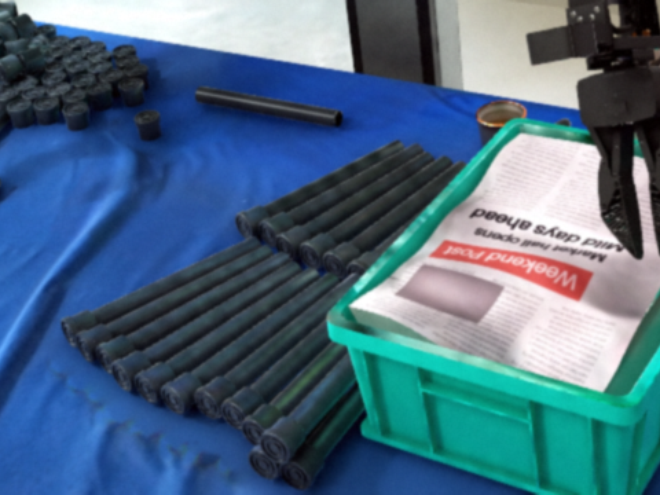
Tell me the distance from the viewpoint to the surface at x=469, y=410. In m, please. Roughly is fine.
1.3m
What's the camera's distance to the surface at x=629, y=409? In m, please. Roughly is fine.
1.2m
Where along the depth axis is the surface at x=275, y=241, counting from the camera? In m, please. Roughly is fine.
1.7m
